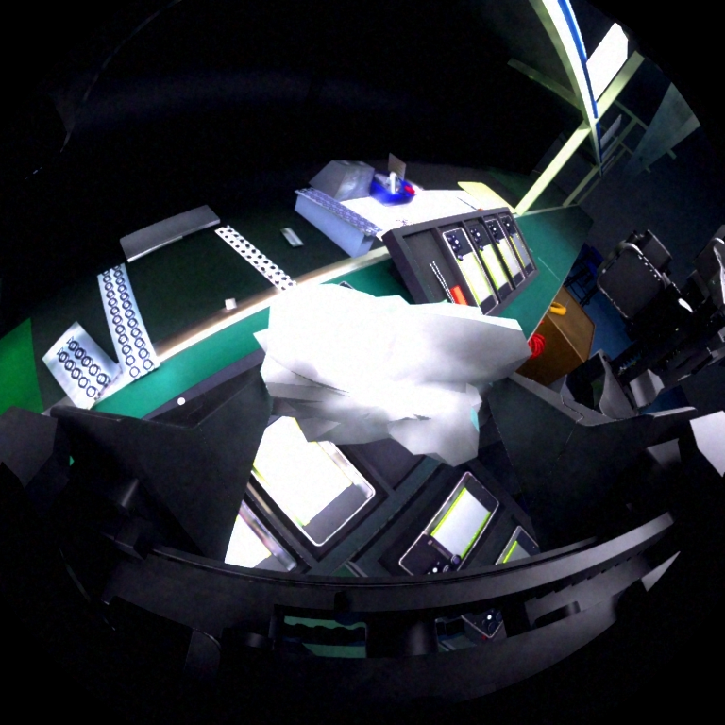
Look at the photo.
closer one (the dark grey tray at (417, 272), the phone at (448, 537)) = phone
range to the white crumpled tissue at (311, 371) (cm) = 9
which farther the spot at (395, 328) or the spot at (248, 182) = spot at (248, 182)
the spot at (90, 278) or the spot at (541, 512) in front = spot at (541, 512)
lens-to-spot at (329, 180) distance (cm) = 52
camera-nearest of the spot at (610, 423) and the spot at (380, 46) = spot at (610, 423)
